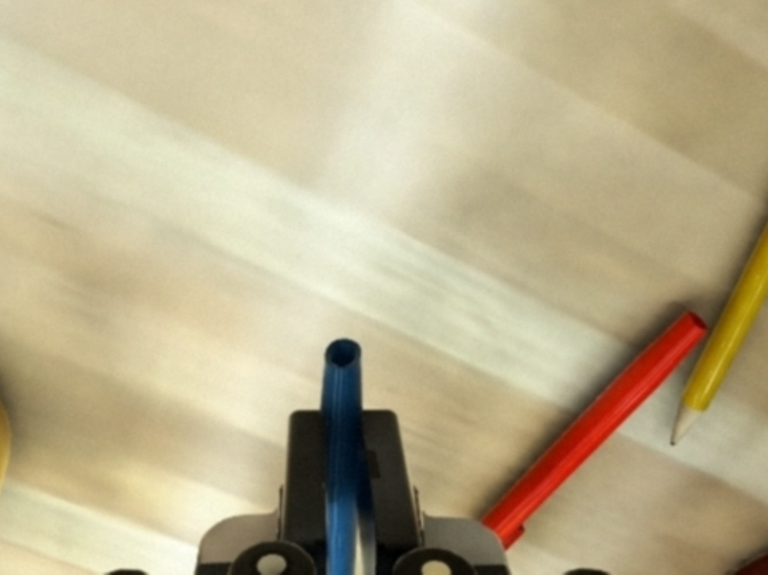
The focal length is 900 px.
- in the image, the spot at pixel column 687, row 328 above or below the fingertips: above
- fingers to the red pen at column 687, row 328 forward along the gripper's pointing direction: 6.4 centimeters
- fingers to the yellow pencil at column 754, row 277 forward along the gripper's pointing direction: 6.4 centimeters
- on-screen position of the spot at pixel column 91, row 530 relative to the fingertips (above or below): below
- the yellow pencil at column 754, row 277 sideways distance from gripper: right 10.6 centimeters
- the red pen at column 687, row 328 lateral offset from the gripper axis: right 9.2 centimeters
